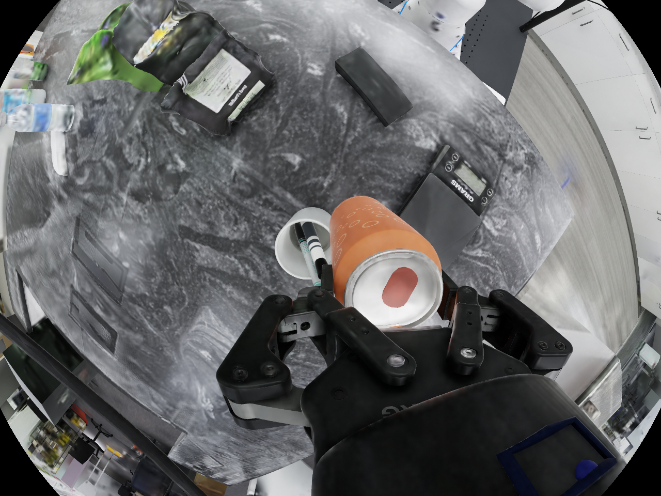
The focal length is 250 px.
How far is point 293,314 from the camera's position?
0.370 feet

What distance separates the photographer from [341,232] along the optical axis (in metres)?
0.168

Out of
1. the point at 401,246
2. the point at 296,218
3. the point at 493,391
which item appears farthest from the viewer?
the point at 296,218

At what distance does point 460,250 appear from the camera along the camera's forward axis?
384 mm

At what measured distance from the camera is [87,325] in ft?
1.669

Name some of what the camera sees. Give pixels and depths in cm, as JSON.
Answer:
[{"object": "marker", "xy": [311, 233], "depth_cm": 35.0}, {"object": "black rectangular block", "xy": [368, 75], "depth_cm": 30.2}, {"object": "black snack bag", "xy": [207, 81], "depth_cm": 25.5}]

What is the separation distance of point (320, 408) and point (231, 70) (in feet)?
1.216

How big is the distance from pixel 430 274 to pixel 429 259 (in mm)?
11

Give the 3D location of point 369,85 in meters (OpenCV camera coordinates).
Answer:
(0.056, -0.232, 0.307)

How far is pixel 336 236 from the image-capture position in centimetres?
17.4

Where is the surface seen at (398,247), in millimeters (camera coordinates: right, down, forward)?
(33, 0, 121)

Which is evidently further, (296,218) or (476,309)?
(296,218)

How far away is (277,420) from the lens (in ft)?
0.225

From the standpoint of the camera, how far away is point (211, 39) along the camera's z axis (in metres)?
0.246

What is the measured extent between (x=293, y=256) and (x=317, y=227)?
0.062 metres

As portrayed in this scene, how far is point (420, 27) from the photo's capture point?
365 mm

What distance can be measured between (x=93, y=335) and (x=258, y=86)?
0.853 metres

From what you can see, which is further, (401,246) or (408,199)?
(408,199)
